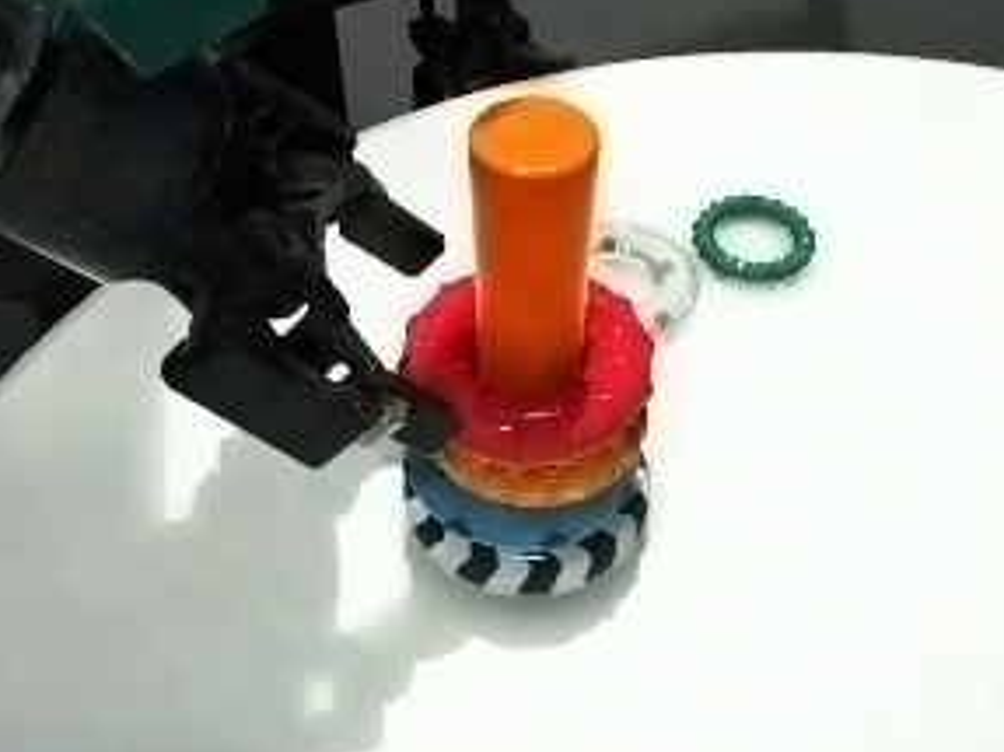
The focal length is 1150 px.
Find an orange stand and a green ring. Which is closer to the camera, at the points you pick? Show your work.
Orange stand: at (543, 267), depth ≈ 36.3 cm
Green ring: at (722, 257), depth ≈ 58.0 cm
Depths: 36.3 < 58.0
Closer to the camera: orange stand
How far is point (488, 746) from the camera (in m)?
0.432
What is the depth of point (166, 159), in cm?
31.6
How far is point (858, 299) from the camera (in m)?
0.579
